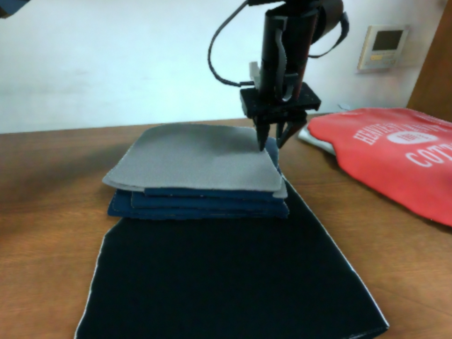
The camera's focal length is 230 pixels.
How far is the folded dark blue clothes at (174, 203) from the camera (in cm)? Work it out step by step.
Physical span ≈ 26.0 cm
Endpoints: (110, 203), (285, 203)
Span in the image = 285 - 110 = 175 px
Depth = focal length × physical span / span in the image = 230 × 26.0 / 175 = 34.2 cm
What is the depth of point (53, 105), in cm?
70.1
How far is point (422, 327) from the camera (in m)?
0.212
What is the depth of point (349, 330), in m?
0.202
